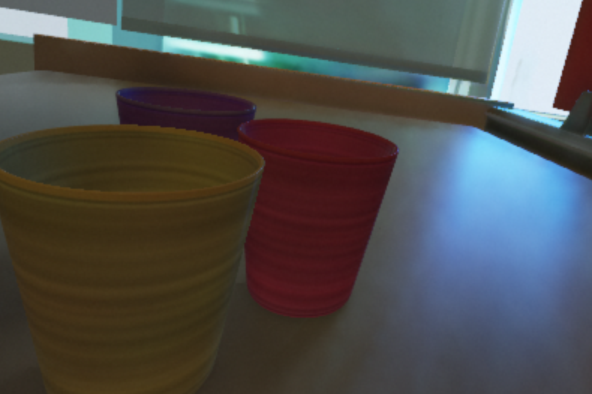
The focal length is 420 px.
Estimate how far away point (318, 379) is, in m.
0.163
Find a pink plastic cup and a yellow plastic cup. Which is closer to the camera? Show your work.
Pink plastic cup: at (285, 247), depth ≈ 18.2 cm
Yellow plastic cup: at (137, 274), depth ≈ 11.1 cm
Depths: 11.1 < 18.2
Closer: yellow plastic cup
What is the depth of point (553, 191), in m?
0.510
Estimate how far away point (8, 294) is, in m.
0.183
